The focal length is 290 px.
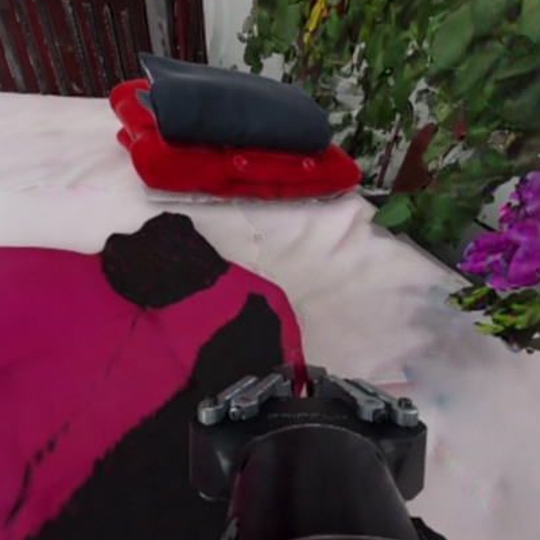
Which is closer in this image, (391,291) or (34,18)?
(391,291)

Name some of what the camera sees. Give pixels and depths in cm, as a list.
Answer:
- folded red garment (166, 166): 43.6 cm
- folded dark grey garment (191, 100): 43.1 cm

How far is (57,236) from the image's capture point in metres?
0.403

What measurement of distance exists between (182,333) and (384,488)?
25.5cm

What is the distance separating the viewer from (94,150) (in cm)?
58.6

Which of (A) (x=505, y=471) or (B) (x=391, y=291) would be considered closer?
(A) (x=505, y=471)

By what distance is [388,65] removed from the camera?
58.1cm

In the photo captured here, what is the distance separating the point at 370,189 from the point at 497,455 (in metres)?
1.868

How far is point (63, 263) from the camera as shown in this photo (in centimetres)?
35.2

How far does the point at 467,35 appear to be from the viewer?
1.534ft

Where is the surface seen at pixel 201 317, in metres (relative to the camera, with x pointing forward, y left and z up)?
(0.298, 0.069, -0.055)

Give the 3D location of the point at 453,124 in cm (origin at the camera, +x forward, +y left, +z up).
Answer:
(50.3, -31.7, 23.6)

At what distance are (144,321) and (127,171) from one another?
1.066 ft

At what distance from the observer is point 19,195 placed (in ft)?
1.501

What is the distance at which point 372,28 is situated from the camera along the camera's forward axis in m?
0.624

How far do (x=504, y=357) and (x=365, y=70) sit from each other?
2.222 ft

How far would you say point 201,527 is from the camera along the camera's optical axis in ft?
0.537
